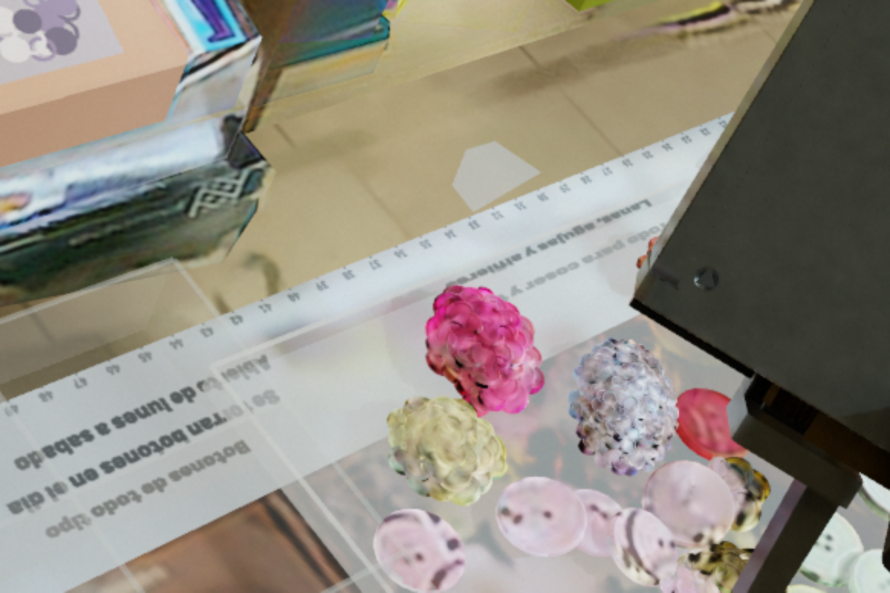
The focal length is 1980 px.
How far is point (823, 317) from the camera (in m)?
0.371
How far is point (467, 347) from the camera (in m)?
0.532
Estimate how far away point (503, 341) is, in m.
0.534
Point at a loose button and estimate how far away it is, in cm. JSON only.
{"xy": [698, 508], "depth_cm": 53.2}
